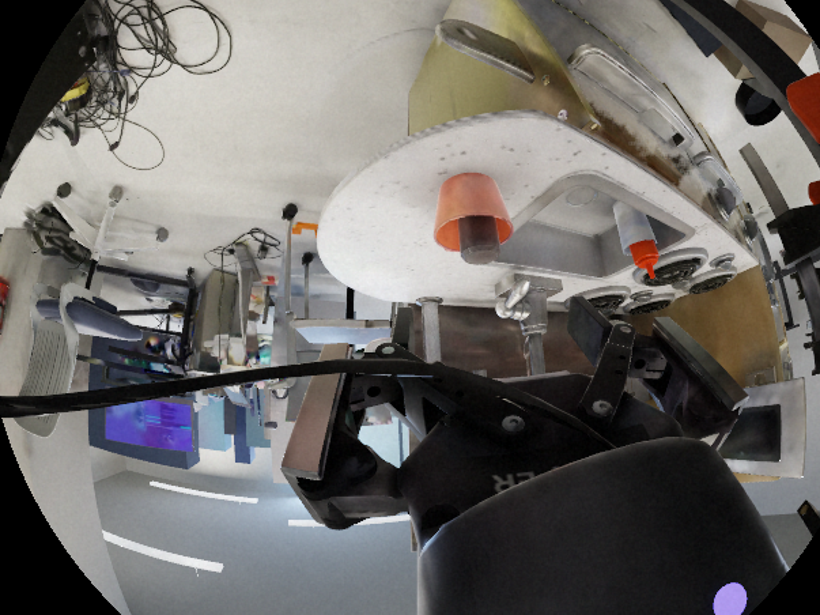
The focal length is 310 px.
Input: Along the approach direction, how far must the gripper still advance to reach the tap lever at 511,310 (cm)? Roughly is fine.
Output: 20 cm
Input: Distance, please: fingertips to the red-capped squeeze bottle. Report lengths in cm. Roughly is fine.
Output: 27 cm
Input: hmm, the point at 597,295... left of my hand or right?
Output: Right
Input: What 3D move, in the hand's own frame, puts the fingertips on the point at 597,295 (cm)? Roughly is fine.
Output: Right 25 cm, down 13 cm and forward 28 cm
